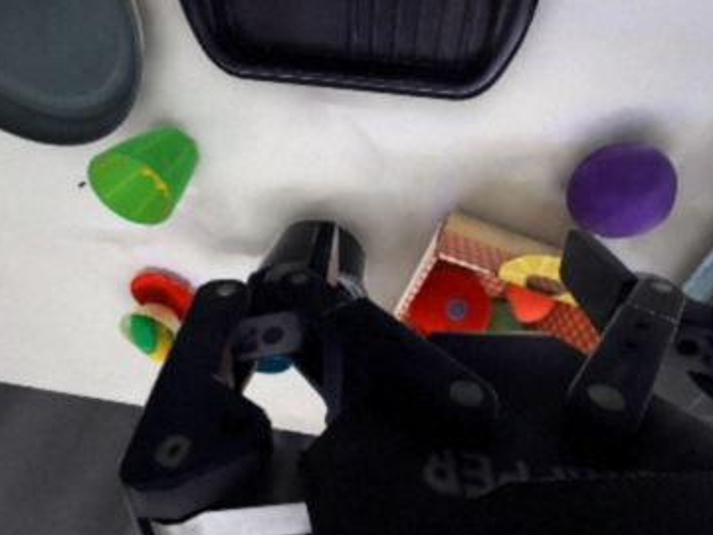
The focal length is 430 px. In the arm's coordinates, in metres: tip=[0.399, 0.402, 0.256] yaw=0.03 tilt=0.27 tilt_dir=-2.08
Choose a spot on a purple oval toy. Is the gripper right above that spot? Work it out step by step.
Purple oval toy: at (614, 207)
Going straight down, the gripper lands at: (452, 60)
Offset right in the picture ≈ 0.138 m
Offset up in the picture ≈ -0.082 m
Picture right, in the arm's axes = (cos(yaw), sin(yaw)) = (cos(0.03), sin(0.03)) = (1.000, 0.030)
Picture up, in the arm's axes = (-sin(yaw), cos(yaw)) = (-0.030, 1.000)
Move = offset right * picture right + offset up * picture up = 0.138 * (1.000, 0.030) + (-0.082) * (-0.030, 1.000) = (0.140, -0.078) m
Target = tip + move = (0.399, 0.402) + (0.140, -0.078) = (0.539, 0.324) m
Distance to move = sqrt(0.140^2 + (-0.078)^2) = 0.160 m
Lined up (within 0.02 m)? 0.160 >= 0.02, so no
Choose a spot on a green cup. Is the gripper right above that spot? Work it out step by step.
Green cup: at (175, 171)
Going straight down, the gripper lands at: (452, 60)
Offset right in the picture ≈ -0.232 m
Offset up in the picture ≈ -0.097 m
Picture right, in the arm's axes = (cos(yaw), sin(yaw)) = (cos(0.03), sin(0.03)) = (1.000, 0.030)
Picture up, in the arm's axes = (-sin(yaw), cos(yaw)) = (-0.030, 1.000)
Move = offset right * picture right + offset up * picture up = -0.232 * (1.000, 0.030) + (-0.097) * (-0.030, 1.000) = (-0.229, -0.104) m
Target = tip + move = (0.399, 0.402) + (-0.229, -0.104) = (0.170, 0.298) m
Distance to move = sqrt((-0.229)^2 + (-0.104)^2) = 0.252 m
Lined up (within 0.02 m)? 0.252 >= 0.02, so no
